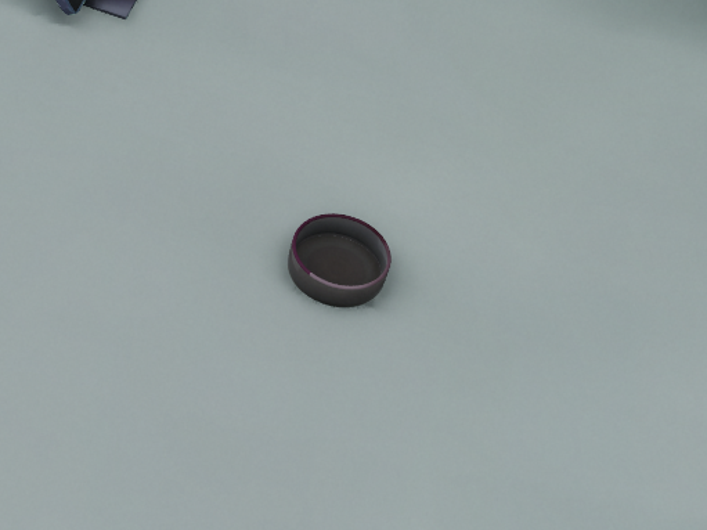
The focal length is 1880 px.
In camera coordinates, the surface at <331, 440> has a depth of one hundred eighteen centimetres.
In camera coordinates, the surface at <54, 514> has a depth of one hundred ten centimetres.
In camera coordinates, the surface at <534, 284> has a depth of one hundred thirty-one centimetres.
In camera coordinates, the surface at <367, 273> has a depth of one hundred twenty-eight centimetres.
